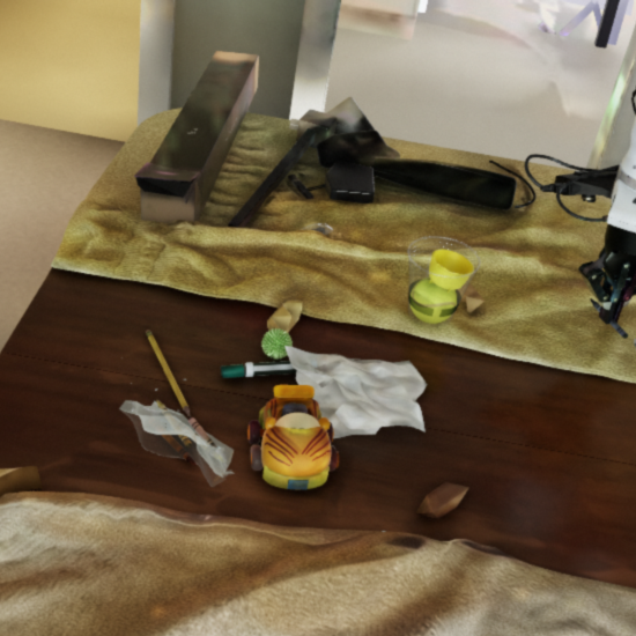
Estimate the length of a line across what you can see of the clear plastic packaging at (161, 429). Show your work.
Real size ≈ 13.8 cm
Endpoints: (121, 406), (228, 467)
Apparent size = sqrt((228 - 121)^2 + (467 - 406)^2) = 123 px
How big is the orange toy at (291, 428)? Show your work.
Real size ≈ 12.6 cm
Endpoints: (286, 385), (298, 489)
Apparent size = sqrt((298 - 286)^2 + (489 - 385)^2) = 105 px
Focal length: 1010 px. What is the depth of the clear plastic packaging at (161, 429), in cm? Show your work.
Depth = focal length * real size / apparent size = 1010 * 13.8 / 123 = 113.3 cm
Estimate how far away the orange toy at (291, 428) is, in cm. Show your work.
Depth = focal length * real size / apparent size = 1010 * 12.6 / 105 = 121.2 cm
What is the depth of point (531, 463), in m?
1.219
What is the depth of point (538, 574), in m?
1.072
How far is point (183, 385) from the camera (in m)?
1.258
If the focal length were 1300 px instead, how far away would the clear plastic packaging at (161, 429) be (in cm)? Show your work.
Depth = focal length * real size / apparent size = 1300 * 13.8 / 123 = 145.9 cm
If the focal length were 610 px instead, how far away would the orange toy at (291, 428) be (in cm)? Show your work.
Depth = focal length * real size / apparent size = 610 * 12.6 / 105 = 73.2 cm
